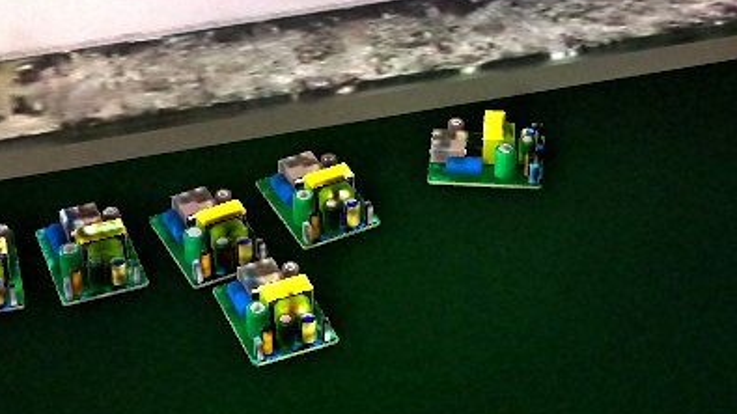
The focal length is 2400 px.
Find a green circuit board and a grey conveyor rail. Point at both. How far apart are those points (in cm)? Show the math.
Green circuit board: at (273, 321), depth ≈ 82.2 cm
Grey conveyor rail: at (101, 116), depth ≈ 89.2 cm
Offset across the image ≈ 9.6 cm
Depth offset = 89.2 - 82.2 = 7.0 cm
Straight-line distance = √(offset across the image² + depth offset²) = √(9.6² + 7.0²) = 11.9 cm
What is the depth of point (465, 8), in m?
0.949
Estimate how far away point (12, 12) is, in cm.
94.7
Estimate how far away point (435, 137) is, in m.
0.897
